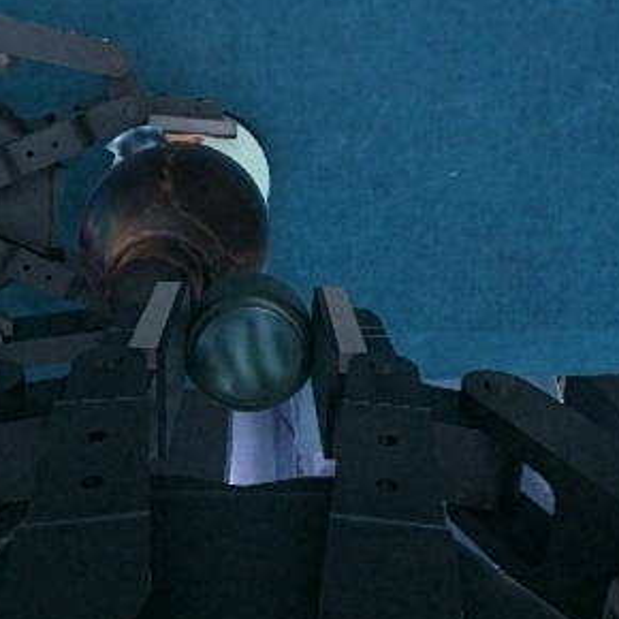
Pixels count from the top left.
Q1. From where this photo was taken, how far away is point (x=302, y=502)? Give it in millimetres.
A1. 85 millimetres or so.

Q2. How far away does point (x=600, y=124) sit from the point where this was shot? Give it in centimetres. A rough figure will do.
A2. Approximately 37 centimetres.

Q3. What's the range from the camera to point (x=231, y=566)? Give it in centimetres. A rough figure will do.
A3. I'd estimate 8 centimetres.

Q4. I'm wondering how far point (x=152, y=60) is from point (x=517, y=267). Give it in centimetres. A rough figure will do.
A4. I'd say 23 centimetres.

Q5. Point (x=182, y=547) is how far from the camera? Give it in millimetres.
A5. Looks like 77 millimetres.

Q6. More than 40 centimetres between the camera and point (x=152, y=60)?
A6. No.

